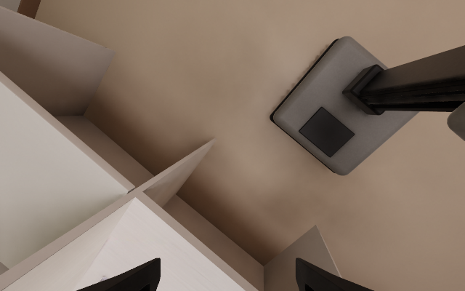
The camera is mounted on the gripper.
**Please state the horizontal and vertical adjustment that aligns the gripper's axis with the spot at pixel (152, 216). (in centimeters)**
18.0 cm left, 8.4 cm down.

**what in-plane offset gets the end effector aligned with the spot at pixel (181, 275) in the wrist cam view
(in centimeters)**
12.0 cm left, 23.6 cm down.

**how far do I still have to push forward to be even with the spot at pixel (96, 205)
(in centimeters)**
29.5 cm.

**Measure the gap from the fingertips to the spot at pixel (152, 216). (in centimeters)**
33.8 cm.

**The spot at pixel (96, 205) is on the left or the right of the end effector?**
Left.

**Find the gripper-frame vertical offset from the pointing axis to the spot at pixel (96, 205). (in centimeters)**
6.7 cm down.

